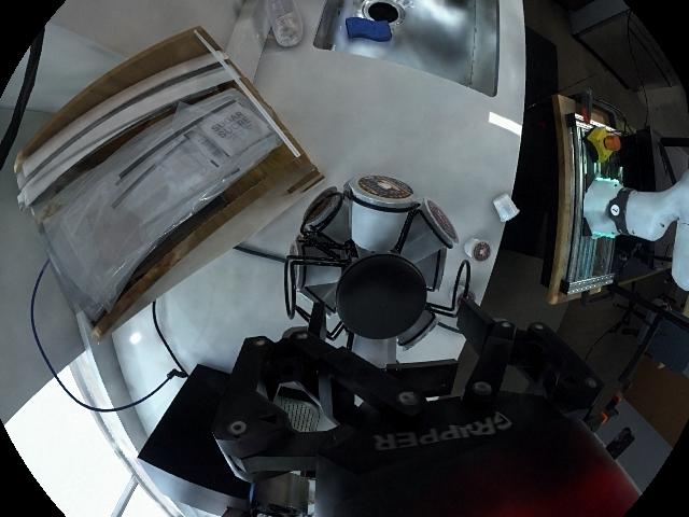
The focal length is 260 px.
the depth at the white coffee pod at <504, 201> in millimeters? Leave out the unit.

459

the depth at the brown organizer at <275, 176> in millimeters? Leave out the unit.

161

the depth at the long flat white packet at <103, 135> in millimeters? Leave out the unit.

119

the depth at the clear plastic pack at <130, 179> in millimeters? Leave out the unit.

124

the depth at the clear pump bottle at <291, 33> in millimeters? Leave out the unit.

356

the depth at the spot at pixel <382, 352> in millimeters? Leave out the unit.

203

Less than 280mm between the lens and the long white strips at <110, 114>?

yes

